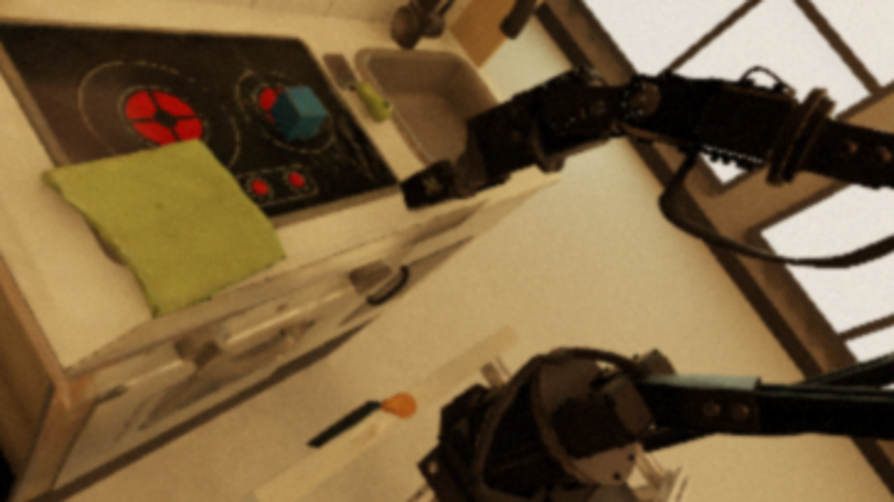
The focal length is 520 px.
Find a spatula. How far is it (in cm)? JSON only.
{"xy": [348, 77], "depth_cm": 54.3}
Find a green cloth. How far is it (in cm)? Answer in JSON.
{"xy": [146, 207], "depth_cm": 32.3}
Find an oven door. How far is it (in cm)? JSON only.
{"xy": [232, 370], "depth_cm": 47.8}
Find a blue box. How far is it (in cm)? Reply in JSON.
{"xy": [304, 121], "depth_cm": 42.9}
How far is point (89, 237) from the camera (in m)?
0.308
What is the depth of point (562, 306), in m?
1.893
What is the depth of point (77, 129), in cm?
33.2
